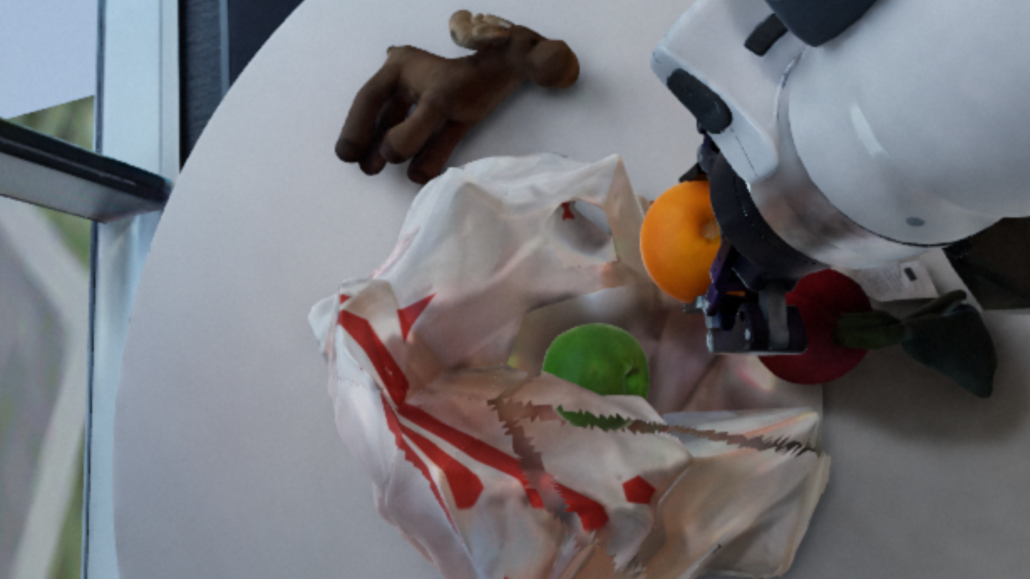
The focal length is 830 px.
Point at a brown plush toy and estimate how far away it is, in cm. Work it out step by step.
Position in the image: (427, 144)
Edges: (341, 160), (534, 30)
Size in the image = √((534 - 341)² + (160 - 30)²) = 233 px
Actual size ≈ 19.9 cm
Distance = focal length · actual size / size in the image = 830 · 19.9 / 233 = 70.9 cm
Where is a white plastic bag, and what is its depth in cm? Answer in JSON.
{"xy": [504, 481], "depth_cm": 48.7}
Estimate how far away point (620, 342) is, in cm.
57.9
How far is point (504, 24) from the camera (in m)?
0.699
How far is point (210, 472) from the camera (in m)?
0.743
